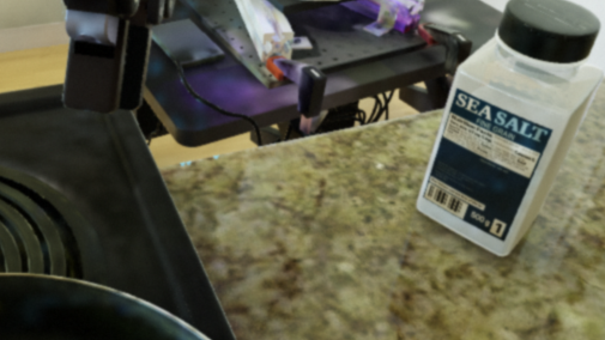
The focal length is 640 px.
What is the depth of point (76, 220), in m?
0.388
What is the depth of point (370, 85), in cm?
83.7
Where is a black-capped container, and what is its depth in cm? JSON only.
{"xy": [500, 95], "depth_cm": 39.6}
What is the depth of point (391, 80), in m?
0.852
